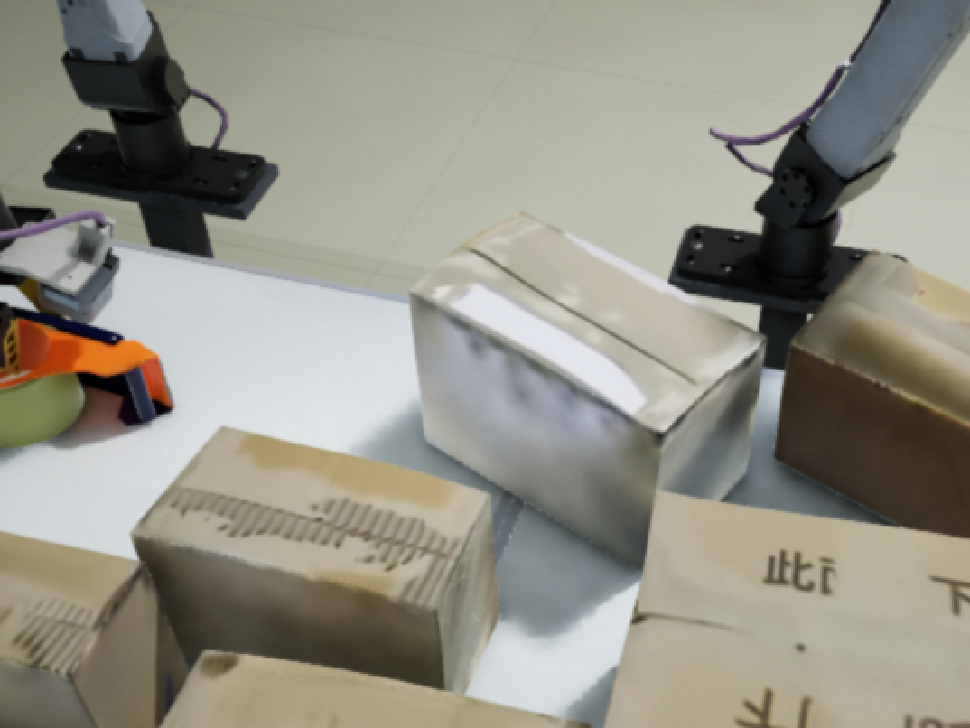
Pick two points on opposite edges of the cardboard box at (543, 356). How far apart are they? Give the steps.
True span ≈ 27.5 cm
Endpoints: (419, 281), (741, 476)
Apparent span = √((741 - 419)² + (476 - 281)²) = 376 px
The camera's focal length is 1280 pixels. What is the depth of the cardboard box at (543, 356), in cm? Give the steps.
Depth = focal length × true span / apparent span = 1280 × 27.5 / 376 = 93.6 cm
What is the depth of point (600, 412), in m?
0.838
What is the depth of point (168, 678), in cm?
81.1
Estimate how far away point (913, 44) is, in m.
0.904
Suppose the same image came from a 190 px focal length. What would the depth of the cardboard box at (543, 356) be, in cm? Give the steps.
Depth = focal length × true span / apparent span = 190 × 27.5 / 376 = 13.9 cm
